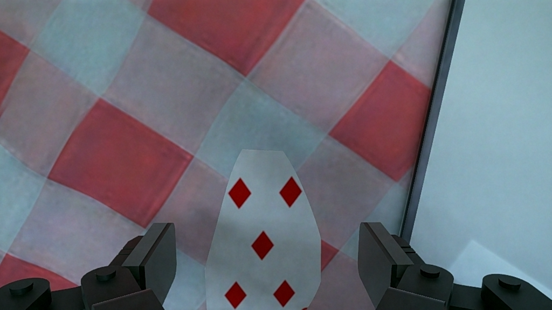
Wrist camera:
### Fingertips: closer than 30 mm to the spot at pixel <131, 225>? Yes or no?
No

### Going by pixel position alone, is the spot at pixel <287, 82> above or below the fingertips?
Above

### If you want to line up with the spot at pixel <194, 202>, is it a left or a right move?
Left

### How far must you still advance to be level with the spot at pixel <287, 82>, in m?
0.031 m

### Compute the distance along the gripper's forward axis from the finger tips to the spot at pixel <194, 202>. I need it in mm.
31 mm

